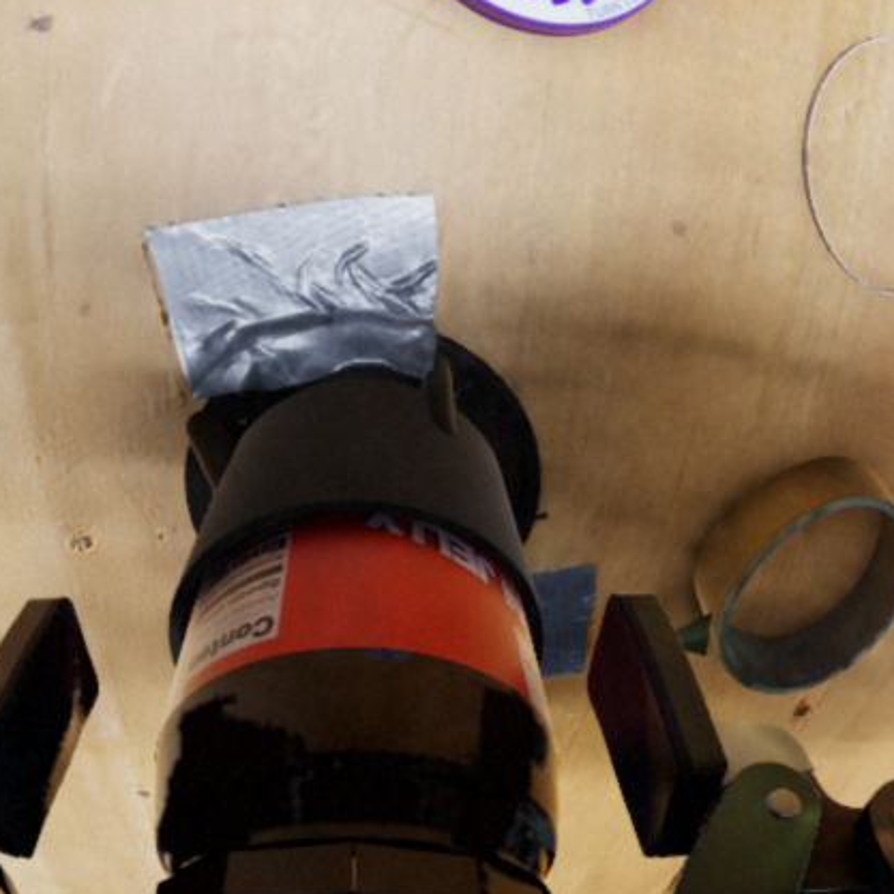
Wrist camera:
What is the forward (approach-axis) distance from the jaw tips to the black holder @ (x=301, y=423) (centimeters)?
4.6 cm

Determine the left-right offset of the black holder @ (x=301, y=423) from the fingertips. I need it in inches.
Left 0.4 in

